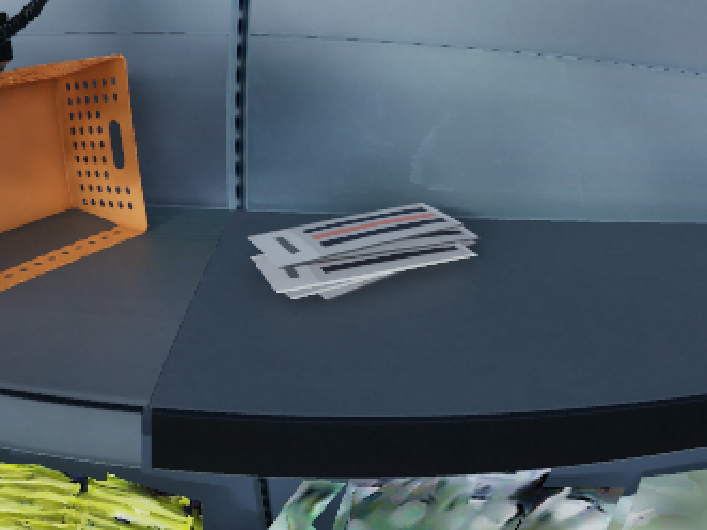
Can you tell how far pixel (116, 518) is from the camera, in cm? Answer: Roughly 75.1 cm.
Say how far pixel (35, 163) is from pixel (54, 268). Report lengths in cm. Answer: Somewhere around 14.7 cm.
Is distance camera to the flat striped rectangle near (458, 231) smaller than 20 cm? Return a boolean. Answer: False
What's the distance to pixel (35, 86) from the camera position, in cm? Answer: It's roughly 55.4 cm from the lens.
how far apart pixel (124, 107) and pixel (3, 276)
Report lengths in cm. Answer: I get 18.9 cm.
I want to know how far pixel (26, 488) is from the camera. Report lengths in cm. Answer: Maybe 76.9 cm.
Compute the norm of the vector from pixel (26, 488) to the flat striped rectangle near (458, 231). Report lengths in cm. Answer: Roughly 71.1 cm in a straight line.
